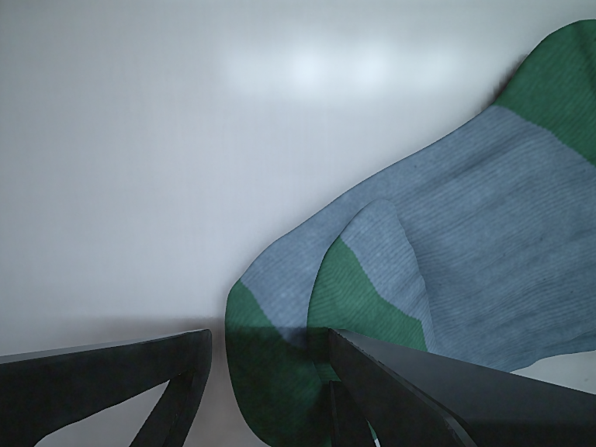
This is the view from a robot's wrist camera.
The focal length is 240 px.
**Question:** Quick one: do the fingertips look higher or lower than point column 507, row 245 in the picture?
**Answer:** Lower

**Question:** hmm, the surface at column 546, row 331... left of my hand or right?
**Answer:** Right

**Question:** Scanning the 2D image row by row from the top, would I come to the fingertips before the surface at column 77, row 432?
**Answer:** Yes

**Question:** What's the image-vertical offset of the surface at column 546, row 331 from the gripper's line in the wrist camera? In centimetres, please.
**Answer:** Up: 0.4 cm

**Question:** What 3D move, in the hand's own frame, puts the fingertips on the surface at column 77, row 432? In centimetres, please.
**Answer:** Left: 8.7 cm, down: 4.9 cm and forward: 2.1 cm

